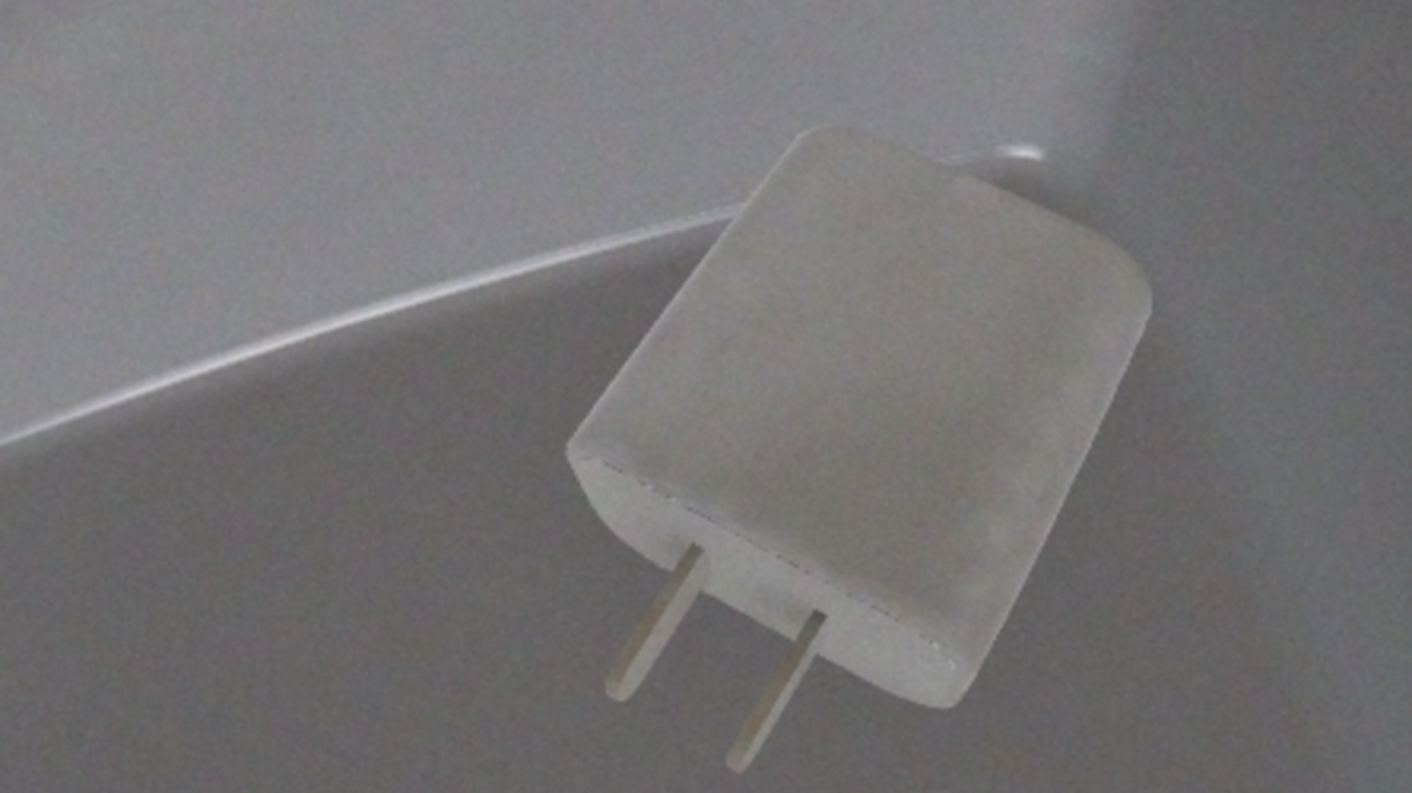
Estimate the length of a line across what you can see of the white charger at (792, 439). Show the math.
Real span: about 3.9 cm
Edge pixels: (630, 358), (1033, 560)
Apparent span = sqrt((1033 - 630)^2 + (560 - 358)^2) = 451 px
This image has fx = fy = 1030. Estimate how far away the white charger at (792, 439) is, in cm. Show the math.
Depth = focal length * real span / apparent span = 1030 * 3.9 / 451 = 8.9 cm
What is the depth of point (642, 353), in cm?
9.1
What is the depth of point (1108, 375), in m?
0.091
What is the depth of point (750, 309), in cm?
9.1
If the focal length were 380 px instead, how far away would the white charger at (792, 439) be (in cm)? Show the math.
Depth = focal length * real span / apparent span = 380 * 3.9 / 451 = 3.3 cm
